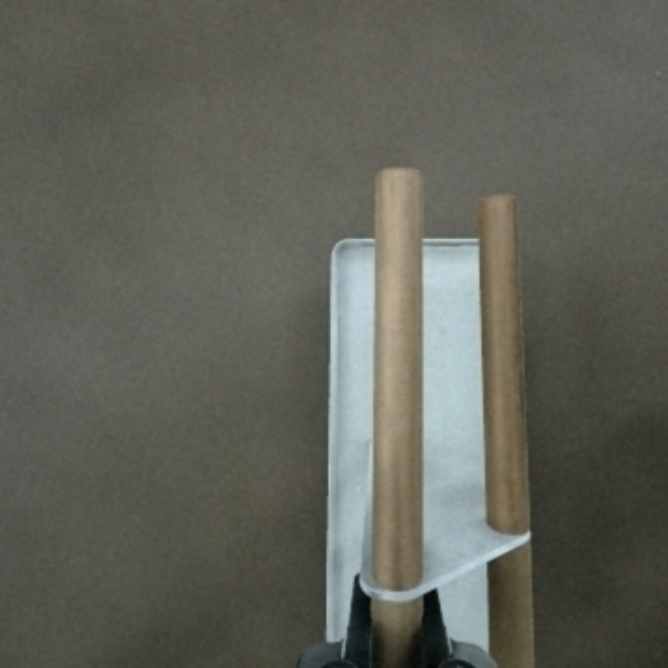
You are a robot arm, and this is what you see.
Which is closer to where the photo was taken from, point column 392, row 633 or point column 441, row 83?
point column 392, row 633

Does the camera see point column 515, row 254 from a shorter distance than point column 575, row 624?
yes

How much more depth does point column 25, row 473 have than point column 392, row 433? I need it in centimeters.
around 22.7 cm

If I'm looking through this camera, how far away is point column 239, row 40? I need it in centimeters.
around 31.0 cm

Checking: how far is point column 575, row 624 from point column 515, row 254? I need it in centimeters.
around 30.3 cm

Based on this photo, what's the distance between point column 239, row 40 and point column 392, row 633? I need it in centimeters.
around 38.5 cm

How much distance lies between point column 25, row 473 and point column 441, row 83, point to point? I need it in centimeters.
around 43.1 cm

